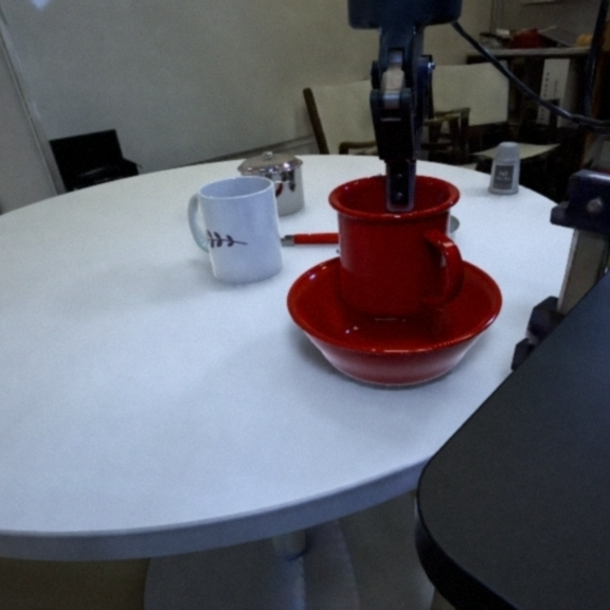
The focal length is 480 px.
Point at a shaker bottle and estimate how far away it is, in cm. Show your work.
Pixel: (500, 174)
Opposite edges: (503, 195), (506, 142)
Apparent span = √((506 − 503)² + (195 − 142)²) = 53 px
Actual span ≈ 7.7 cm
Distance = focal length × actual span / apparent span = 480 × 7.7 / 53 = 69.7 cm
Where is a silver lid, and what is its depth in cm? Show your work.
Pixel: (270, 161)
Opposite edges: (239, 165), (299, 159)
Apparent span = √((299 − 239)² + (165 − 159)²) = 60 px
Actual span ≈ 8.7 cm
Distance = focal length × actual span / apparent span = 480 × 8.7 / 60 = 69.6 cm
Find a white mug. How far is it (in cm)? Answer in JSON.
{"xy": [229, 209], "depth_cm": 48.0}
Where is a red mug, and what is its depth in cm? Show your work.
Pixel: (416, 267)
Opposite edges: (340, 248), (453, 241)
Apparent span = √((453 − 340)² + (248 − 241)²) = 113 px
Actual span ≈ 8.1 cm
Distance = focal length × actual span / apparent span = 480 × 8.1 / 113 = 34.4 cm
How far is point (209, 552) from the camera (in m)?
1.02
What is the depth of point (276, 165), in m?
0.67
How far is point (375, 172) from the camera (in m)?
0.89
